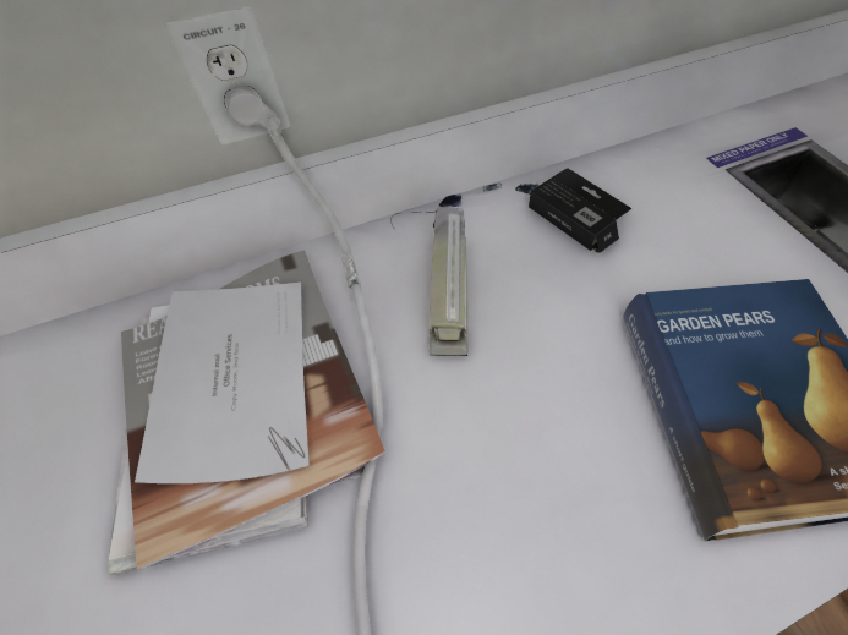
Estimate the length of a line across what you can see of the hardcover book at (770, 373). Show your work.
True size ~ 23.8 cm
Edges: (738, 285), (826, 524)
Size in pixels = sqrt((826 - 738)**2 + (524 - 285)**2) = 255 px
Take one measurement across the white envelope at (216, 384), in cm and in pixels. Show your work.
True size ~ 14.5 cm
Edges: (153, 387), (303, 380)
Size in pixels = sqrt((303 - 153)**2 + (387 - 380)**2) = 150 px
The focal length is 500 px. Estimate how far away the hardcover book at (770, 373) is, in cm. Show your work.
Depth = focal length * true size / size in pixels = 500 * 23.8 / 255 = 46.7 cm
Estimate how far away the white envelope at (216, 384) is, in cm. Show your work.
Depth = focal length * true size / size in pixels = 500 * 14.5 / 150 = 48.3 cm
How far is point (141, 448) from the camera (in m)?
0.455
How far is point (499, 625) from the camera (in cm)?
39.7
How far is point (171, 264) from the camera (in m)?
0.584
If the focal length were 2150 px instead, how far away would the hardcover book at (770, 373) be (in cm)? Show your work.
Depth = focal length * true size / size in pixels = 2150 * 23.8 / 255 = 200.7 cm
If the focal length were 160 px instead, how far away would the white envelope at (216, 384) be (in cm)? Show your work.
Depth = focal length * true size / size in pixels = 160 * 14.5 / 150 = 15.5 cm
